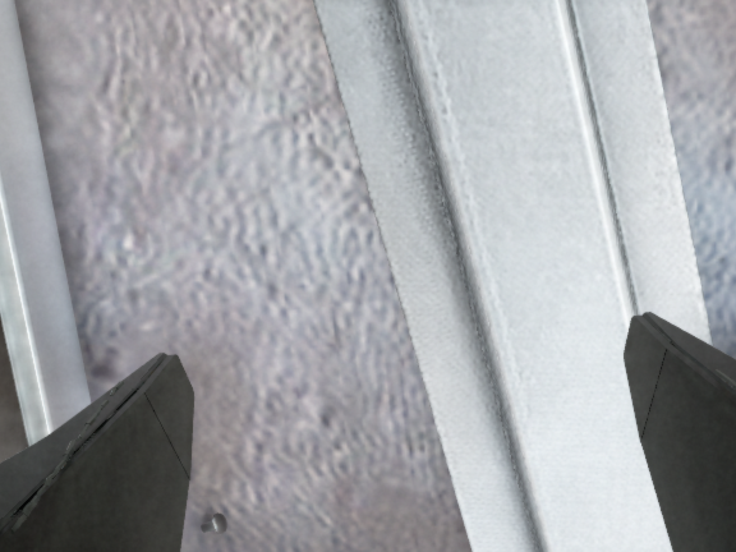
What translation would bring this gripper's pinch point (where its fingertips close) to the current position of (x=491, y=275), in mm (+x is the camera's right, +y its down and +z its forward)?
(29, -7, 133)

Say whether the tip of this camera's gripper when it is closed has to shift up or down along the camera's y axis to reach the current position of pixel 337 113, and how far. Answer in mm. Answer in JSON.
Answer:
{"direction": "up", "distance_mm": 51}

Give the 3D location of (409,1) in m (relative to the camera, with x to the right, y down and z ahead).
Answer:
(0.011, -0.070, 0.258)

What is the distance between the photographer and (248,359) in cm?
29.9

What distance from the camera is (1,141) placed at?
0.810 feet

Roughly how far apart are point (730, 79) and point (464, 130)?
0.240 feet

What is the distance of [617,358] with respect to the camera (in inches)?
11.25

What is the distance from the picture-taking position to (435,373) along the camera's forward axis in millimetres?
297

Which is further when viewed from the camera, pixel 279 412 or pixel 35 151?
pixel 279 412

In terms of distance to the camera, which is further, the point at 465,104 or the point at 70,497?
the point at 465,104

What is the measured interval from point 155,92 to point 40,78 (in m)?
0.03

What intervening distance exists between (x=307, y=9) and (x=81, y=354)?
0.387 ft

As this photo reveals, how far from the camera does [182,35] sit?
0.27 meters

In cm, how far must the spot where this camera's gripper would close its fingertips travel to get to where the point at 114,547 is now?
5.1

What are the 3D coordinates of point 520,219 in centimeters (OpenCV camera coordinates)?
(4.1, -1.5, 27.5)

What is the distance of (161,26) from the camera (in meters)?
0.27

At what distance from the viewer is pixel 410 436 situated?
0.30 meters

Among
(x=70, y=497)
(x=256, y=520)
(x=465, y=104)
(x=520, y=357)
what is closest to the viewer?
(x=70, y=497)

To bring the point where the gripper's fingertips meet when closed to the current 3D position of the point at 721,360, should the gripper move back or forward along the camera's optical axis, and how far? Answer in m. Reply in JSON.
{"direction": "back", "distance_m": 0.028}

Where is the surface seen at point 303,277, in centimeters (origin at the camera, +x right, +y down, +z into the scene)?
(-1.8, 0.1, 29.1)

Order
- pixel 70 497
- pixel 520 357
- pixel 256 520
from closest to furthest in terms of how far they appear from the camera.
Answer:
pixel 70 497 → pixel 520 357 → pixel 256 520

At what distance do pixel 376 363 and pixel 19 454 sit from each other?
19.3 centimetres

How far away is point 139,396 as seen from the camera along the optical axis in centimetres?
12.9

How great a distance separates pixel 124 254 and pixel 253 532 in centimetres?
9.5

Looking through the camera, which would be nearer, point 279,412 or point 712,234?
point 712,234

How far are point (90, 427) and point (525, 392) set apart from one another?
190 mm

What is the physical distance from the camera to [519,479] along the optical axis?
12.04 inches
